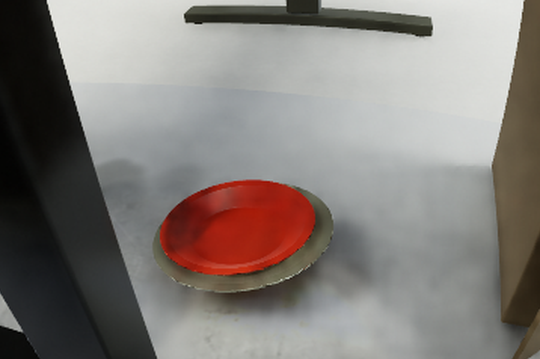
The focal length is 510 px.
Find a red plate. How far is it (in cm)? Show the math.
Position in the image: (234, 236)
Endpoints: (161, 242), (313, 212)
Apparent size = √((313 - 161)² + (242 - 212)²) = 155 px
Physical size ≈ 17.7 cm
Depth = focal length × physical size / apparent size = 510 × 17.7 / 155 = 58.2 cm
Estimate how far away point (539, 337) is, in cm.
40.7
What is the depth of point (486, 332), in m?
0.479
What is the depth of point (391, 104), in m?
0.824
